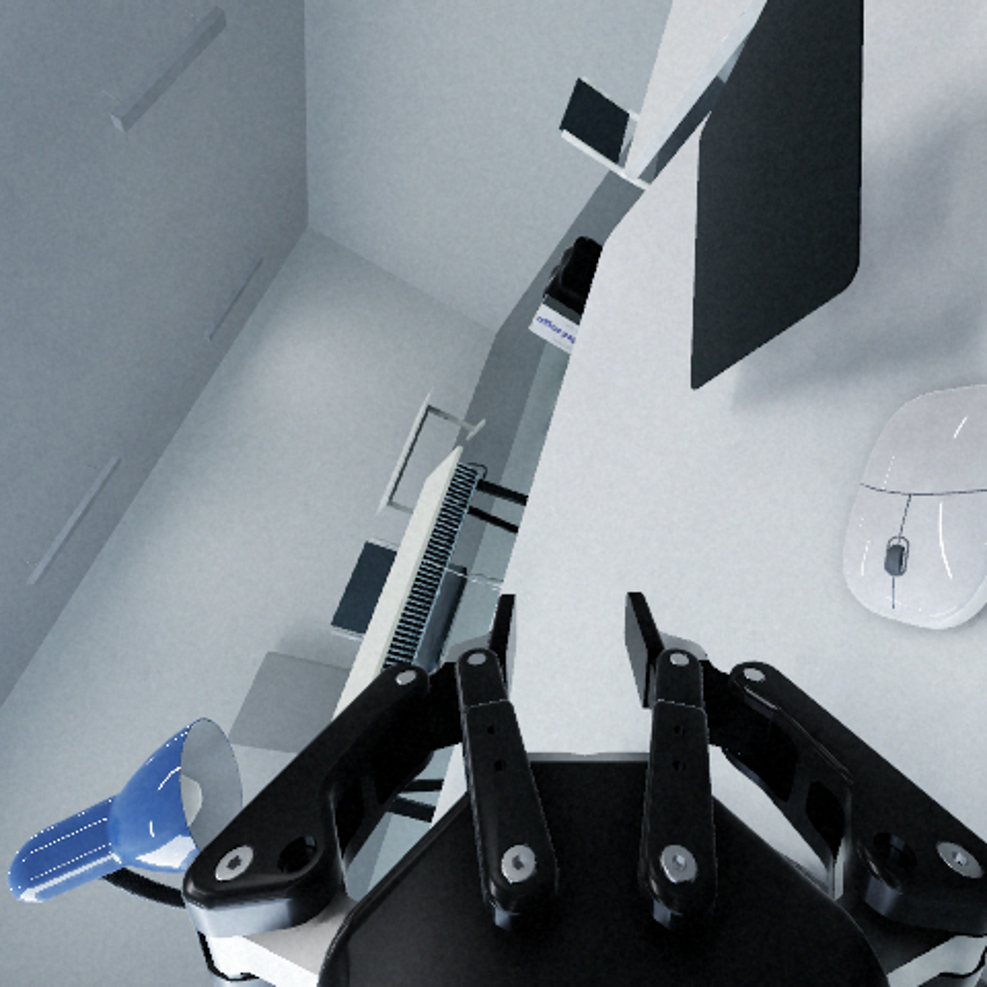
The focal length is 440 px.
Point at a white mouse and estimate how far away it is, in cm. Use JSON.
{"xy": [901, 552], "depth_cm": 19.2}
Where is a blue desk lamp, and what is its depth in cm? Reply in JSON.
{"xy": [107, 831], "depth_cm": 33.4}
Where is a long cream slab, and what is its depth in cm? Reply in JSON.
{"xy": [430, 550], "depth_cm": 141.3}
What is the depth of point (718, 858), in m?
0.076
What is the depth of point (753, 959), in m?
0.064
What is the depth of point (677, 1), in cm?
124.2
